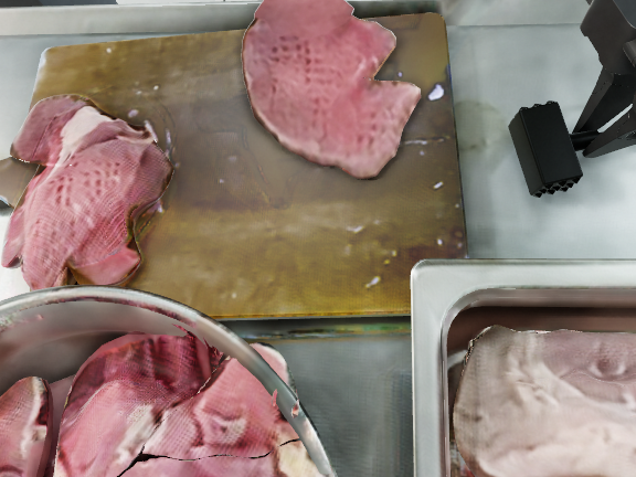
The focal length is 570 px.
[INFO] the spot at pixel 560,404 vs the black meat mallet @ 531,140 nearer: the spot at pixel 560,404
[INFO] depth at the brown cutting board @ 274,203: 0.442 m
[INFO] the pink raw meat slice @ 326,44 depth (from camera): 0.460 m
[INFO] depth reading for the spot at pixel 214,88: 0.466 m
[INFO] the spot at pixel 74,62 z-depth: 0.481 m
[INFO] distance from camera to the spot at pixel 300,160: 0.448 m
